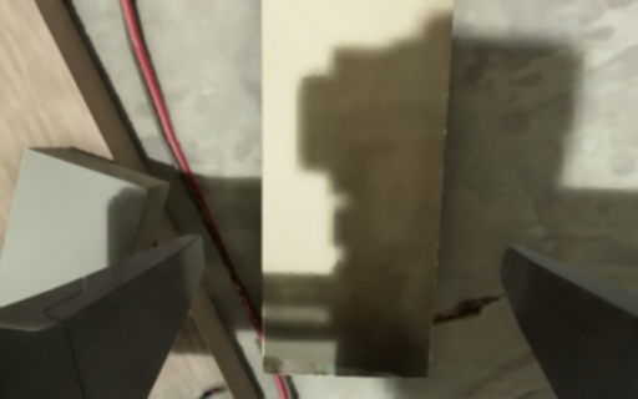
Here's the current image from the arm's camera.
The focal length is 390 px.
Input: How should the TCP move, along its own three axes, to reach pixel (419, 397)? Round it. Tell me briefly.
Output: It's 4 centimetres right, 9 centimetres down and 3 centimetres forward.
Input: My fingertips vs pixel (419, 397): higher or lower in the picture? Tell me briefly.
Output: The fingertips are higher in the picture.
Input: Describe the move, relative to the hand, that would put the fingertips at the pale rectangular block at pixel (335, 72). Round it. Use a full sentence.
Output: The arm brings its fingertips to the pale rectangular block at pixel (335, 72) by translating the gripper 0 centimetres left, 5 centimetres up and 3 centimetres forward.
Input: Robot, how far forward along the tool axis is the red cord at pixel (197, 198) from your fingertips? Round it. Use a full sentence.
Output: The approach-axis offset between the TCP and the red cord at pixel (197, 198) is 5 centimetres.
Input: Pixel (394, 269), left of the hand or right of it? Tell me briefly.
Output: Measured against the claw, pixel (394, 269) lies right.
